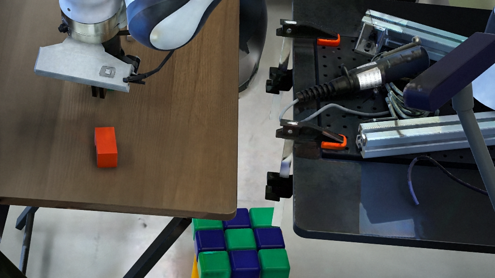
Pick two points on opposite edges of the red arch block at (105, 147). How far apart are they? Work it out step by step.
Actual size ≈ 3.0 cm
Endpoints: (96, 148), (116, 146)
Size in pixels = sqrt((116 - 96)^2 + (148 - 146)^2) = 20 px
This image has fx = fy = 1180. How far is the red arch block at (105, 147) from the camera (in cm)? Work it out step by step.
Depth = focal length * actual size / size in pixels = 1180 * 3.0 / 20 = 177.0 cm
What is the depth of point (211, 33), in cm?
205.5
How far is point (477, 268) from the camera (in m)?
2.668
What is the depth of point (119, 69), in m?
1.639
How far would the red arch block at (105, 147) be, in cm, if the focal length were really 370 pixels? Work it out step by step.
Depth = focal length * actual size / size in pixels = 370 * 3.0 / 20 = 55.5 cm
